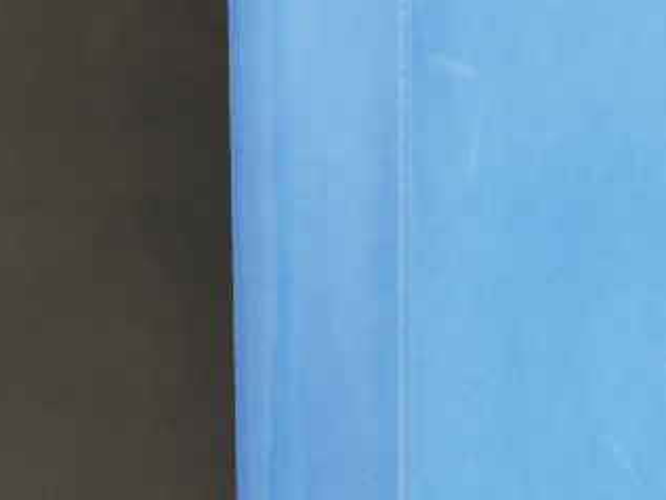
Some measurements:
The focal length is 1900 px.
The spot at 536,471 — depth? 221 mm
Does the camera see the spot at 99,99 at a greater distance than the spot at 530,280? yes
Give the depth of the spot at 173,246 relative to the camera. 296 mm
I'd like to know the distance between the spot at 343,358 and the spot at 530,280. 57 mm
Depth-wise, which is further back, the spot at 608,85 or the spot at 343,358? the spot at 608,85
How far does the spot at 139,17 lie from the point of view of this shot? 291 mm
Distance, the spot at 536,471 to the spot at 608,85? 46 mm
